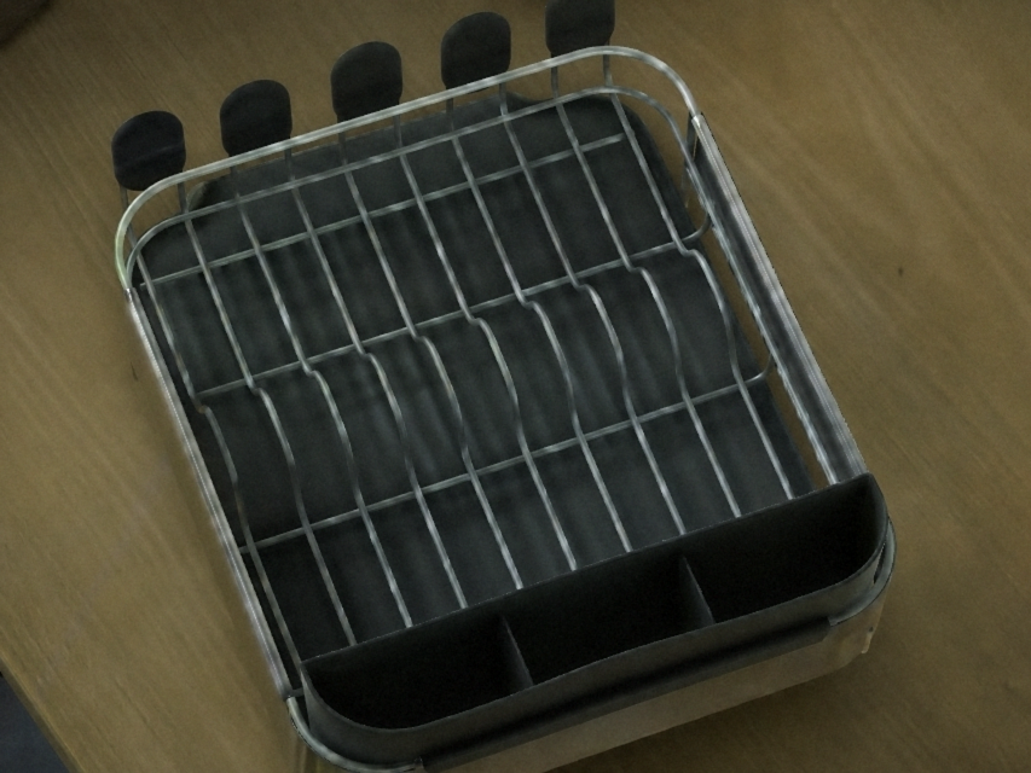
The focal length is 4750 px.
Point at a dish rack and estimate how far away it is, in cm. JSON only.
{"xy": [480, 42], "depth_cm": 251.0}
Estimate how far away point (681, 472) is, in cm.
249.9
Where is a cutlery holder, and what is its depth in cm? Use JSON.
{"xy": [708, 602], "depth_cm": 241.2}
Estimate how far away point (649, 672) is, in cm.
234.4
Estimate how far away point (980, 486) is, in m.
2.544
